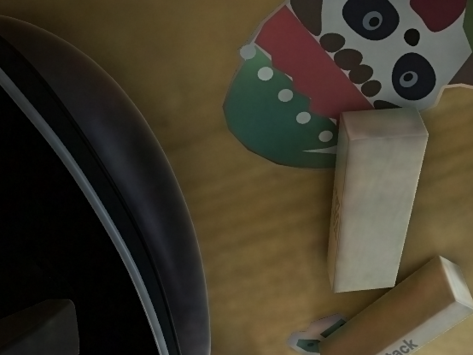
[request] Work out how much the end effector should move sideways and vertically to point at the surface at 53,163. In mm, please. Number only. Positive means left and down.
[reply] 77, -7
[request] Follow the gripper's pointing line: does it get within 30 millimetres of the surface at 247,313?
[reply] nope
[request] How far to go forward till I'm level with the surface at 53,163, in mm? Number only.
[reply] 91
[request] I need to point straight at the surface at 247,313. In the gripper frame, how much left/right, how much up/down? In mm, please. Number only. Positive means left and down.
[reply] 22, 72
